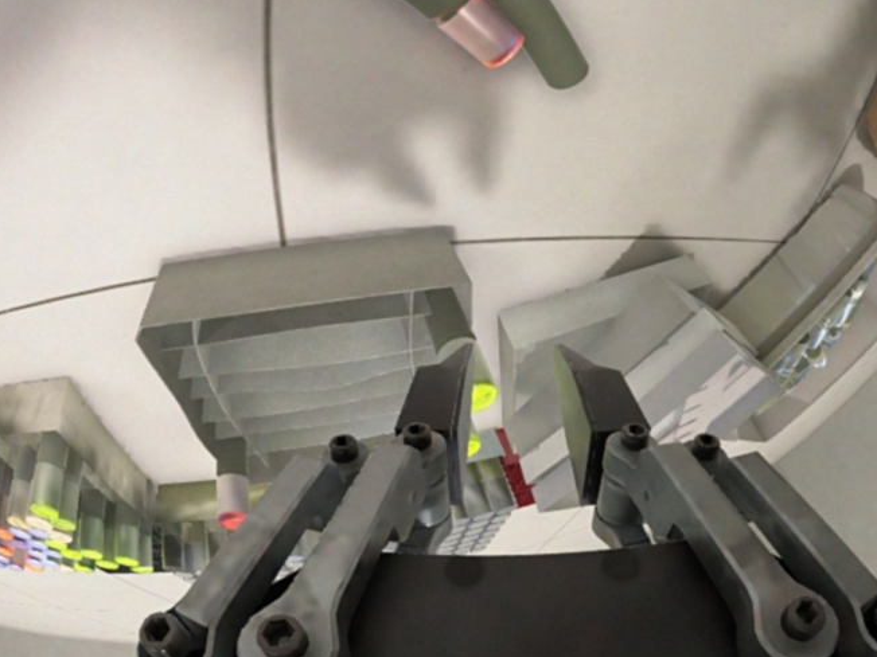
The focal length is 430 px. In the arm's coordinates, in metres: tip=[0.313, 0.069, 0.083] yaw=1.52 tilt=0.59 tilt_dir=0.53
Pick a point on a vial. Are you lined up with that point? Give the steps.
Vial: pixel (522, 10)
Where the gripper would land: (442, 208)
Error right in the image: about 0.030 m
Error up in the image: about 0.092 m
Image right, in the arm's axes = (cos(yaw), sin(yaw)) = (cos(1.52), sin(1.52)) = (0.051, 0.999)
Image up, in the arm's axes = (-sin(yaw), cos(yaw)) = (-0.999, 0.051)
Move = error right * image right + error up * image up = 0.030 * (0.051, 0.999) + 0.092 * (-0.999, 0.051) = (-0.090, 0.035) m
Target = tip + move = (0.313, 0.069) + (-0.090, 0.035) = (0.223, 0.104) m
Distance to move = sqrt((-0.090)^2 + 0.035^2) = 0.097 m
Lined up (within 0.02 m)? 0.097 >= 0.02, so no
